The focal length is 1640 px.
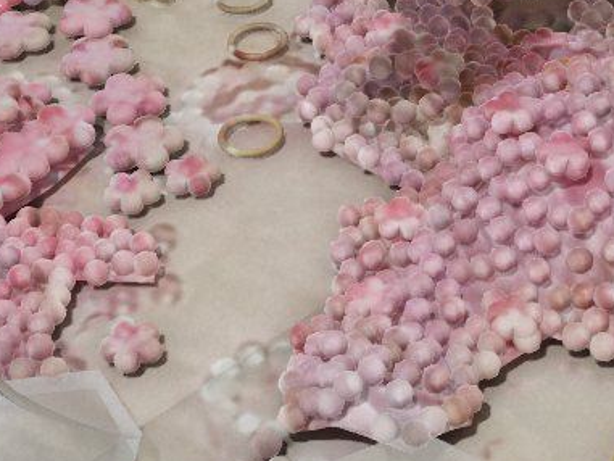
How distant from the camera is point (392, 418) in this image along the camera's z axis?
445mm

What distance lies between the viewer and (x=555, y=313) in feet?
1.560

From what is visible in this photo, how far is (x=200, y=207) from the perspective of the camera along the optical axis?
541mm

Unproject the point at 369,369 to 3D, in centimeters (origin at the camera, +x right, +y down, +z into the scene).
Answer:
(1.7, 3.8, 45.3)

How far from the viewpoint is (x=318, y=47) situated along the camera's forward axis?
0.590 m

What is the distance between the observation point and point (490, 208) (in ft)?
1.622

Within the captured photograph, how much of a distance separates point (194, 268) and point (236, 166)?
5.1 centimetres

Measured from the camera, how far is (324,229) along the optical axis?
526mm

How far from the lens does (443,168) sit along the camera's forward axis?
525mm

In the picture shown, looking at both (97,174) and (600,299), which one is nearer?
(600,299)

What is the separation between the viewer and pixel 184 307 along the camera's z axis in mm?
506

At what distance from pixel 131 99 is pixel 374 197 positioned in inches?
4.23

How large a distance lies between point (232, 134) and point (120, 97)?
0.044m

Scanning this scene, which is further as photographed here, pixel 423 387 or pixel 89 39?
pixel 89 39

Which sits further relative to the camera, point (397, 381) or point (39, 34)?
point (39, 34)

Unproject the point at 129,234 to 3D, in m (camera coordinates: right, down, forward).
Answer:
(-0.056, 0.001, 0.522)

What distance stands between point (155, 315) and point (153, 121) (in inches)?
3.47
